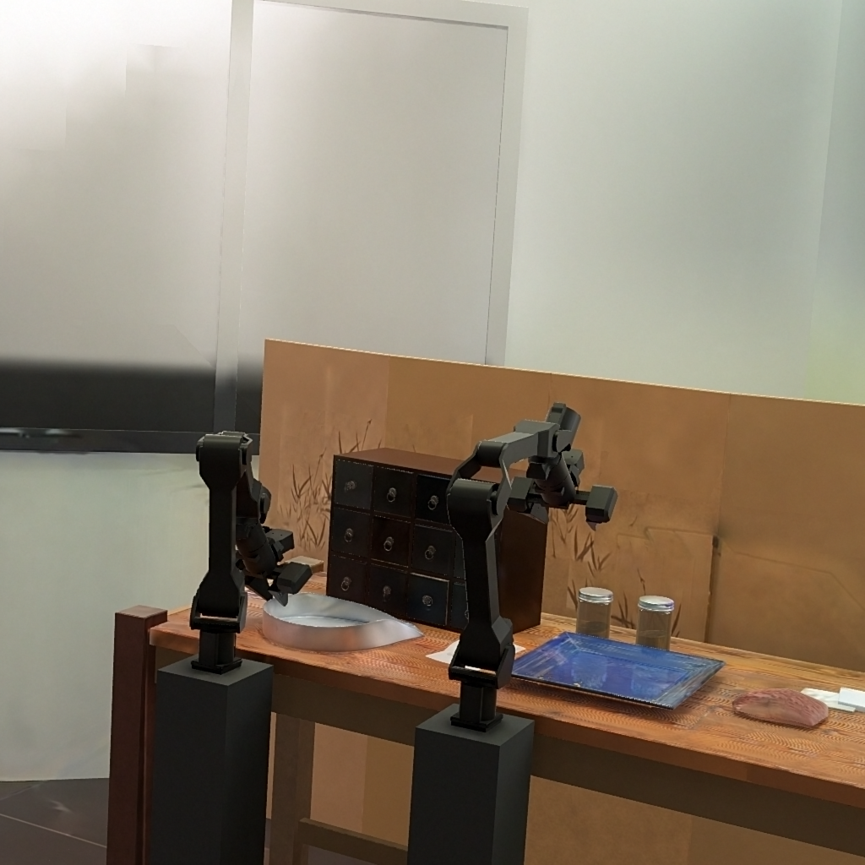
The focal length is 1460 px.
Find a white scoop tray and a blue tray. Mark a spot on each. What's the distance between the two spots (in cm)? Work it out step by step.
White scoop tray: pixel (318, 629), depth ≈ 256.4 cm
Blue tray: pixel (567, 652), depth ≈ 261.4 cm
Gap across the image ≈ 44.6 cm
Depth gap = 261.4 − 256.4 = 5.0 cm
Straight-line distance = √(gap across the image² + depth gap²) = √(44.6² + 5.0²) = 44.9 cm
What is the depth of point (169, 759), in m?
2.43
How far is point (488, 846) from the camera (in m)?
2.18
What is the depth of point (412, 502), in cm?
279.0
